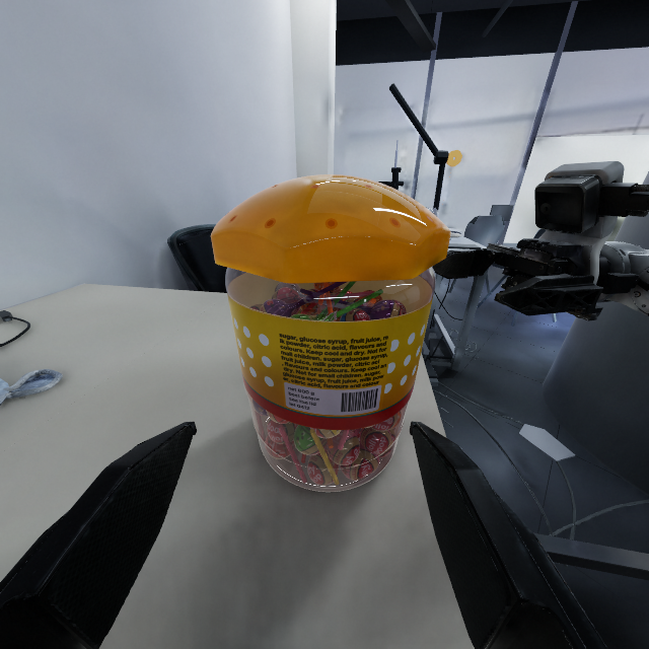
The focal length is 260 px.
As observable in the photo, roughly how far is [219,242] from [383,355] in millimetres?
109

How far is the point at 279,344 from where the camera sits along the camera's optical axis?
139 millimetres

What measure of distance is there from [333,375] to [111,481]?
3.85 inches

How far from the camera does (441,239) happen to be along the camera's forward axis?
0.472 feet

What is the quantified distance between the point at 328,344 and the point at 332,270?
0.127 feet

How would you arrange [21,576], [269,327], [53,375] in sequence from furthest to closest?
[53,375] → [269,327] → [21,576]

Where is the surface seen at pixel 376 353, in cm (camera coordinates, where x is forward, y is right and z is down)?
(14.0, 2.9, 1.6)

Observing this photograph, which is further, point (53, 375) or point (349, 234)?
point (53, 375)

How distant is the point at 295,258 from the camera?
111 millimetres

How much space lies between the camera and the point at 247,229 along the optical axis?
12.1 cm

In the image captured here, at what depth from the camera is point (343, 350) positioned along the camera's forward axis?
0.442 feet

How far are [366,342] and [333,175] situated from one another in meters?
0.096

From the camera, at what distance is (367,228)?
11.3 centimetres

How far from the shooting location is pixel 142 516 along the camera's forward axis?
0.071m

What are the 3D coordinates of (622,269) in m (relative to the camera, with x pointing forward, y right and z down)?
(0.226, 0.262, -0.049)

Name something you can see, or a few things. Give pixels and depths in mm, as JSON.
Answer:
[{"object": "light blue cloth", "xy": [16, 389], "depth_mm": 307}]

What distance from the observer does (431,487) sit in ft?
0.260

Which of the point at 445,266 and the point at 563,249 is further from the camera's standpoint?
the point at 445,266
